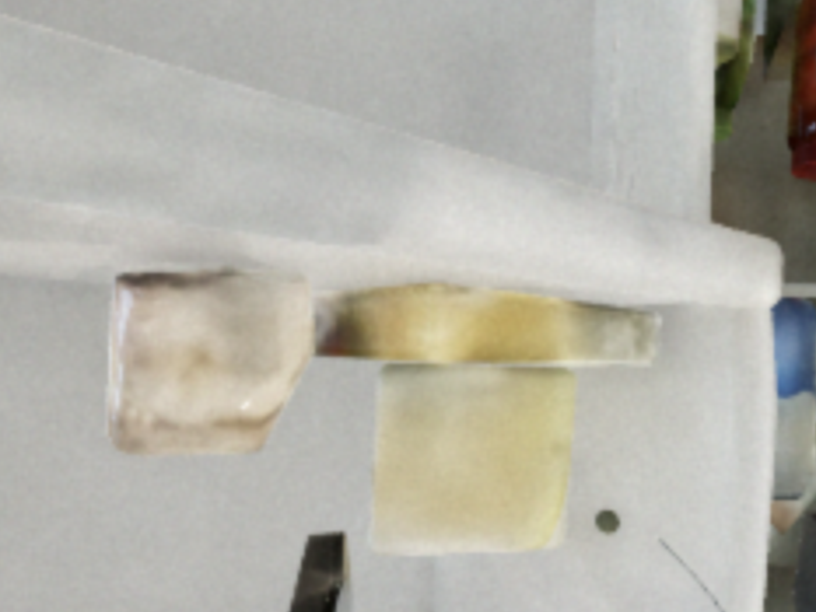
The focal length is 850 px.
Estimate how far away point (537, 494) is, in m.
0.195
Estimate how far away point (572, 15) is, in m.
0.311
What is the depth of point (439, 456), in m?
0.194
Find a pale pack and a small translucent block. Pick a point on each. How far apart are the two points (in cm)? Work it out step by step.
Pale pack: at (457, 456), depth: about 19.4 cm
Small translucent block: at (197, 386), depth: about 17.7 cm
Offset in the image plane: about 5.6 cm
Depth offset = 19.4 - 17.7 = 1.7 cm
Straight-line distance = sqrt(offset in the image plane^2 + depth offset^2) = sqrt(5.6^2 + 1.7^2) = 5.9 cm
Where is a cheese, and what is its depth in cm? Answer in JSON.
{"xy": [446, 319], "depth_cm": 19.1}
